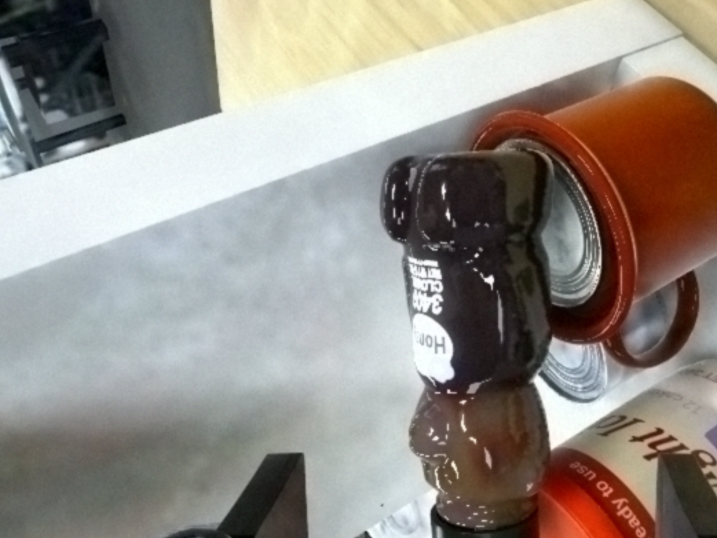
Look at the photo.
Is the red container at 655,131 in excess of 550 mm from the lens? no
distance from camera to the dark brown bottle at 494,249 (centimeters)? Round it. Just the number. 27
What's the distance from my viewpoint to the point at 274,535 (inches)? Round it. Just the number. 6
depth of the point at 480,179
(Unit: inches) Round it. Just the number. 10
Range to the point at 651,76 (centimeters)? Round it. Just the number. 33
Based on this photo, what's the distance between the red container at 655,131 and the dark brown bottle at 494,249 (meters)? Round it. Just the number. 0.08
